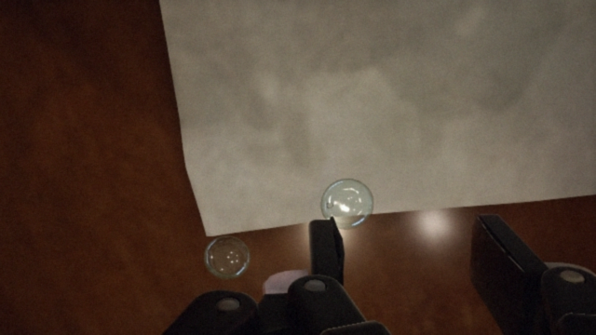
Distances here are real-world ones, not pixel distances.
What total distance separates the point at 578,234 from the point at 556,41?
78mm

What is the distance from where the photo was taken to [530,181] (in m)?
0.219

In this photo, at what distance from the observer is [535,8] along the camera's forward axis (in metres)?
0.201

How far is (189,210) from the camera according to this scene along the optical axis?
0.723ft

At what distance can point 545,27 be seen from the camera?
0.666ft

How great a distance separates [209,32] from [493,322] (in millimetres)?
162

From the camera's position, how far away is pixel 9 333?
0.763 feet

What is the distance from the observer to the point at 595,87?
21.0cm

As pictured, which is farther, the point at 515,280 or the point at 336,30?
the point at 336,30

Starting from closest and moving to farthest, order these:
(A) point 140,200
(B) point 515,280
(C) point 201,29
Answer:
1. (B) point 515,280
2. (C) point 201,29
3. (A) point 140,200

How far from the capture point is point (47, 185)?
21.5cm

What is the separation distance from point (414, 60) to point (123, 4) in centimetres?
10.3

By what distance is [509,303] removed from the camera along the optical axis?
0.139 metres

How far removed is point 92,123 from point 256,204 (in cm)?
6.6

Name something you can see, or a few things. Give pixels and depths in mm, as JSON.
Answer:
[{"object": "clear glass gem", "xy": [351, 203], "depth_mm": 210}]

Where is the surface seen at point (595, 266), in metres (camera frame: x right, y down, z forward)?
(0.120, 0.040, 0.234)

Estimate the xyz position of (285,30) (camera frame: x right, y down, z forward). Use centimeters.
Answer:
(-0.4, -4.8, 20.0)

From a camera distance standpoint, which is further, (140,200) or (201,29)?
(140,200)
